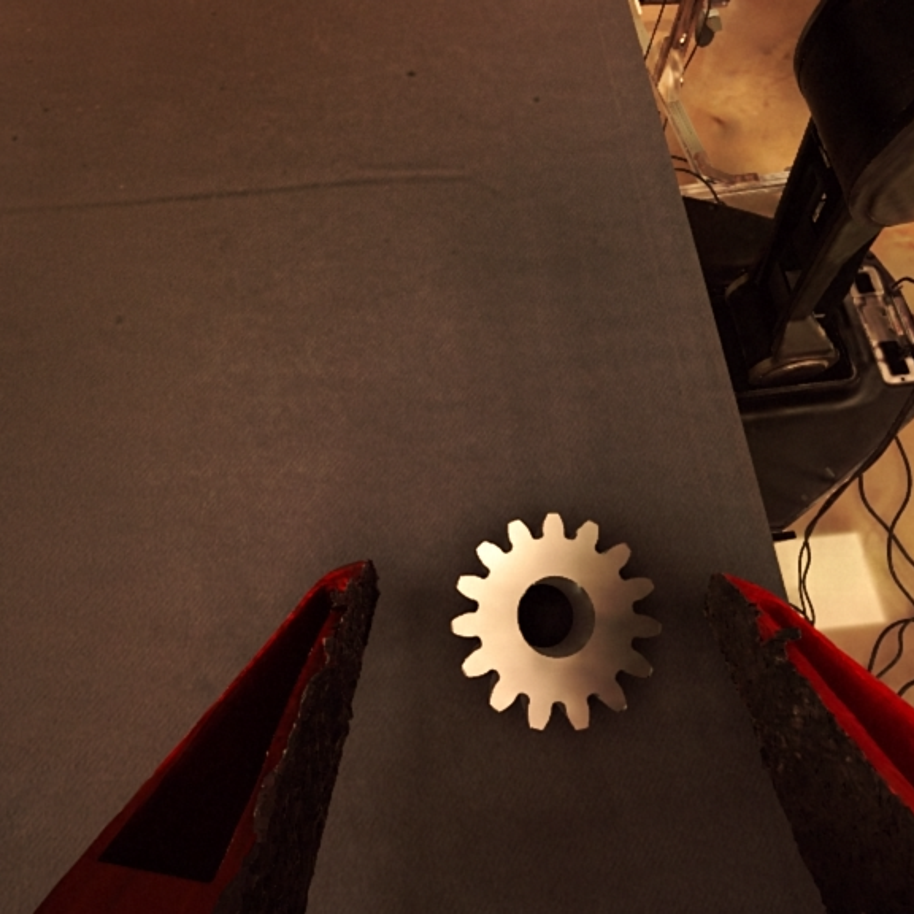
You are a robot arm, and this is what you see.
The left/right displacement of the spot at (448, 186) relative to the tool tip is 1.0 inches left.
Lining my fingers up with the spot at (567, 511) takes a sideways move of 0.4 inches right.
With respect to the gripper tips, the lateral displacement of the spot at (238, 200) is 3.7 inches left.
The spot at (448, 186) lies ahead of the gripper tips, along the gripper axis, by 4.1 inches.
